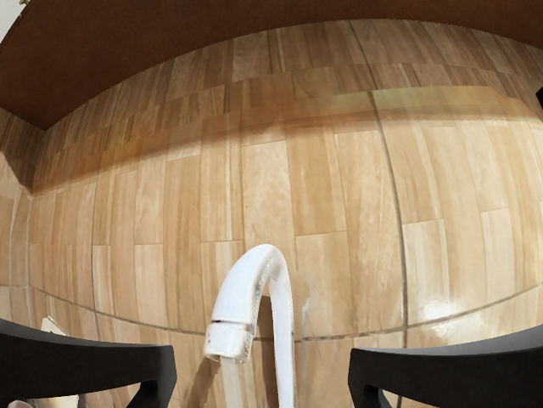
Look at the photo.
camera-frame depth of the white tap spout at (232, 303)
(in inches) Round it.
About 4 in
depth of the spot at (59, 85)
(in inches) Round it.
About 14 in
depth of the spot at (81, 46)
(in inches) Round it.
About 11 in
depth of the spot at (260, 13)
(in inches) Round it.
About 12 in
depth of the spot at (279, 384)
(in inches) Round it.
About 8 in
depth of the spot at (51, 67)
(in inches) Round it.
About 12 in
